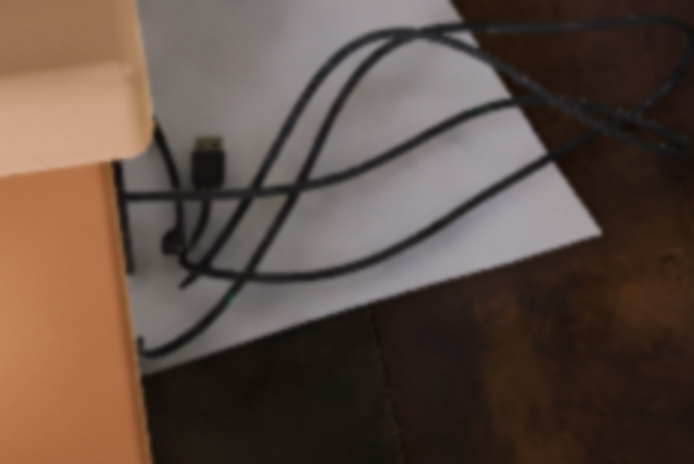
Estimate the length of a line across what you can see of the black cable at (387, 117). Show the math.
Actual size ~ 8.8 cm
Opposite edges: (358, 39), (431, 236)
Size in pixels = sqrt((431 - 358)**2 + (236 - 39)**2) = 210 px
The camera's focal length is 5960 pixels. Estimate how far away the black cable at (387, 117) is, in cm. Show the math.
Distance = focal length * actual size / size in pixels = 5960 * 8.8 / 210 = 249.8 cm
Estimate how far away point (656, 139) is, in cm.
255.1
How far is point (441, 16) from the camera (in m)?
2.620
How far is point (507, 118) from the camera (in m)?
2.565
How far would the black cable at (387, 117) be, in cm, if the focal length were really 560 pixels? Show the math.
Distance = focal length * actual size / size in pixels = 560 * 8.8 / 210 = 23.5 cm
